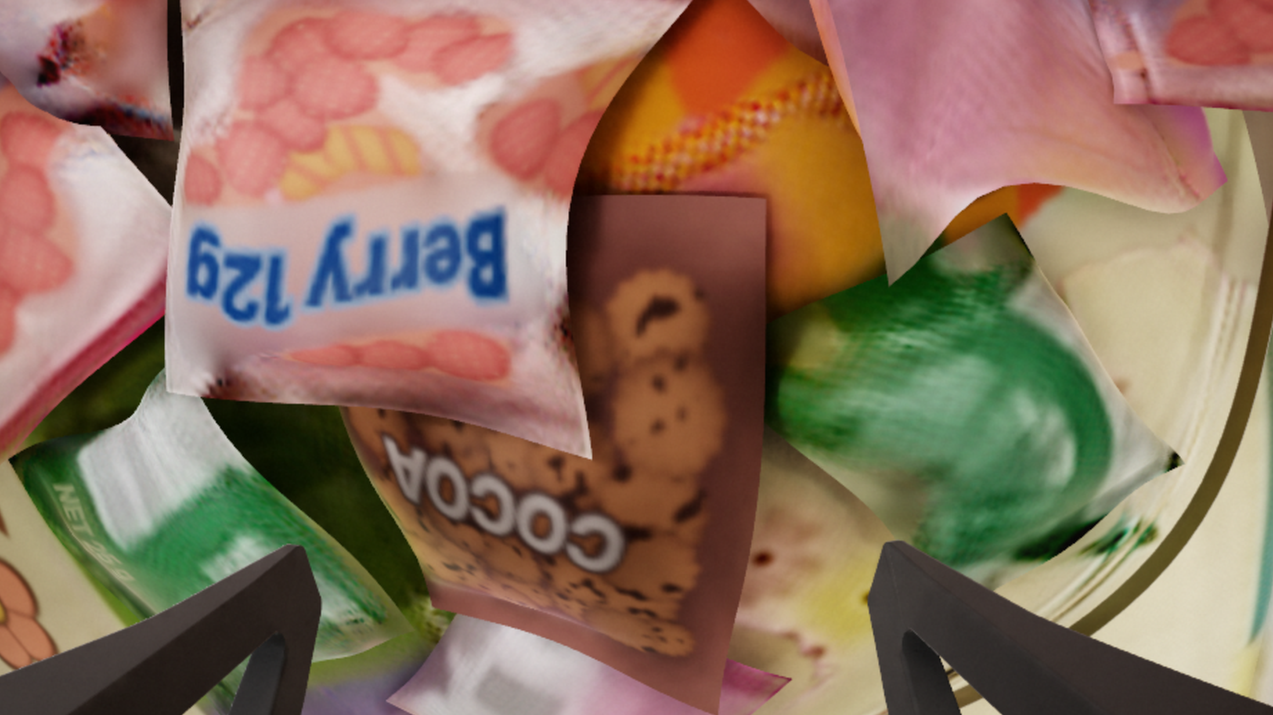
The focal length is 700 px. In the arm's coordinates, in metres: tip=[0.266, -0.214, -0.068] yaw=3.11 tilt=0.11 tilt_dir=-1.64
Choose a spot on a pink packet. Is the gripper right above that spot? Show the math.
Pink packet: at (966, 96)
Going straight down, the gripper lands at: (593, 528)
Offset right in the picture ≈ 0.060 m
Offset up in the picture ≈ 0.074 m
Picture right, in the arm's axes = (cos(yaw), sin(yaw)) = (cos(3.11), sin(3.11)) = (-1.000, 0.032)
Picture up, in the arm's axes = (-sin(yaw), cos(yaw)) = (-0.032, -1.000)
Move = offset right * picture right + offset up * picture up = 0.060 * (-1.000, 0.032) + 0.074 * (-0.032, -1.000) = (-0.062, -0.072) m
Target = tip + move = (0.266, -0.214) + (-0.062, -0.072) = (0.204, -0.286) m
Distance to move = sqrt((-0.062)^2 + (-0.072)^2) = 0.095 m
Lined up (within 0.02 m)? 0.095 >= 0.02, so no
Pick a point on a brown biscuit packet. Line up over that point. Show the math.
Brown biscuit packet: at (692, 400)
Going straight down, the gripper lands at: (593, 528)
Offset right in the picture ≈ 0.017 m
Offset up in the picture ≈ 0.020 m
Picture right, in the arm's axes = (cos(yaw), sin(yaw)) = (cos(3.11), sin(3.11)) = (-1.000, 0.032)
Picture up, in the arm's axes = (-sin(yaw), cos(yaw)) = (-0.032, -1.000)
Move = offset right * picture right + offset up * picture up = 0.017 * (-1.000, 0.032) + 0.020 * (-0.032, -1.000) = (-0.018, -0.019) m
Target = tip + move = (0.266, -0.214) + (-0.018, -0.019) = (0.248, -0.233) m
Distance to move = sqrt((-0.018)^2 + (-0.019)^2) = 0.026 m
Lined up already (within 0.02 m)? 0.026 >= 0.02, so no
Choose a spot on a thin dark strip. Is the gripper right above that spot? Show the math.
Thin dark strip: at (1270, 270)
Going straight down, the gripper lands at: (593, 528)
Offset right in the picture ≈ 0.150 m
Offset up in the picture ≈ 0.048 m
Picture right, in the arm's axes = (cos(yaw), sin(yaw)) = (cos(3.11), sin(3.11)) = (-1.000, 0.032)
Picture up, in the arm's axes = (-sin(yaw), cos(yaw)) = (-0.032, -1.000)
Move = offset right * picture right + offset up * picture up = 0.150 * (-1.000, 0.032) + 0.048 * (-0.032, -1.000) = (-0.152, -0.043) m
Target = tip + move = (0.266, -0.214) + (-0.152, -0.043) = (0.114, -0.257) m
Distance to move = sqrt((-0.152)^2 + (-0.043)^2) = 0.158 m
Lined up (within 0.02 m)? 0.158 >= 0.02, so no
